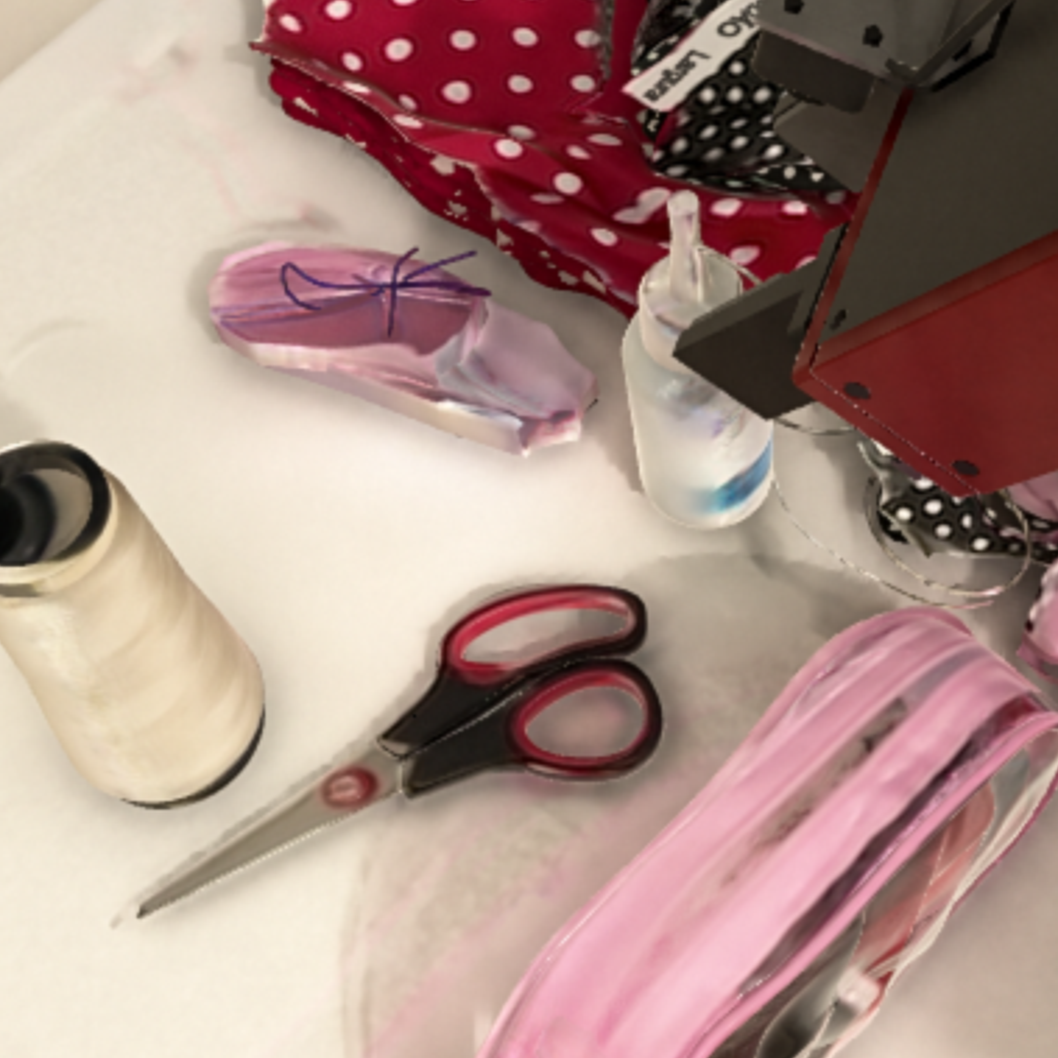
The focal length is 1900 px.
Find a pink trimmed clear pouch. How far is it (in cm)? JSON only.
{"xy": [738, 986], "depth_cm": 38.8}
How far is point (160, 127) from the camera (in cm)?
61.8
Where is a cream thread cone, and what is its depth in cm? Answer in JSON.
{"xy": [180, 688], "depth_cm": 46.5}
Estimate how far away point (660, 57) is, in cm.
57.9
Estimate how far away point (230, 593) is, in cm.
53.7
